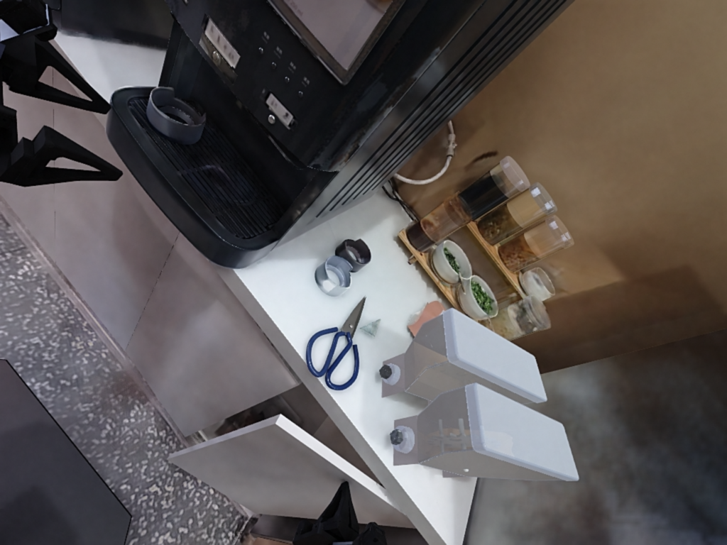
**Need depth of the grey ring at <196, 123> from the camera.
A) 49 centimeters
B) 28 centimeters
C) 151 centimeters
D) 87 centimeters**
A) 49 centimeters

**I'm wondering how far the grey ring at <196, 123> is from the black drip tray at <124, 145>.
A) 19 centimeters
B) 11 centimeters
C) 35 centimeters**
B) 11 centimeters

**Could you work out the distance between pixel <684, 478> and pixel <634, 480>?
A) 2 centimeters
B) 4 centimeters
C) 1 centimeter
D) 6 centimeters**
D) 6 centimeters

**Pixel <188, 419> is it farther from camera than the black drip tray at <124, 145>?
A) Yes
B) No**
A) Yes

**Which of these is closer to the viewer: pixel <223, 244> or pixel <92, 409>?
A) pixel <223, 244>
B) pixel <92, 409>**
A) pixel <223, 244>

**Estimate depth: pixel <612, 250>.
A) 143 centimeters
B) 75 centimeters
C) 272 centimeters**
B) 75 centimeters

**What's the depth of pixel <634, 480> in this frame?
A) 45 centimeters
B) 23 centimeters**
A) 45 centimeters

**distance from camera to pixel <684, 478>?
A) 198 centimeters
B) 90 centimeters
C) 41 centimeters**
C) 41 centimeters

